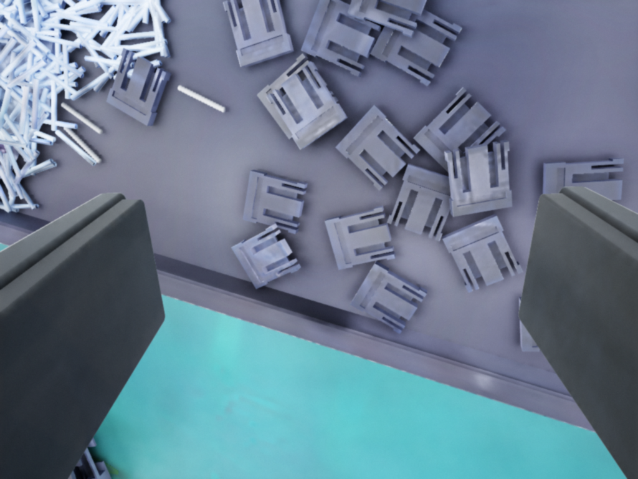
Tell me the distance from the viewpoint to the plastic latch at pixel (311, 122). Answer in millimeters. 148 millimeters
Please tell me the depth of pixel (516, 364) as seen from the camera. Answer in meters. 0.16 meters
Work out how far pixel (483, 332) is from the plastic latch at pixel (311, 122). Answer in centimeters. 9 centimeters
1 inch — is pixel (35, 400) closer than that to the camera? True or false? False
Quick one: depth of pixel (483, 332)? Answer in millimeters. 159 millimeters
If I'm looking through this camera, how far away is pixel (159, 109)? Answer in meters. 0.17 meters
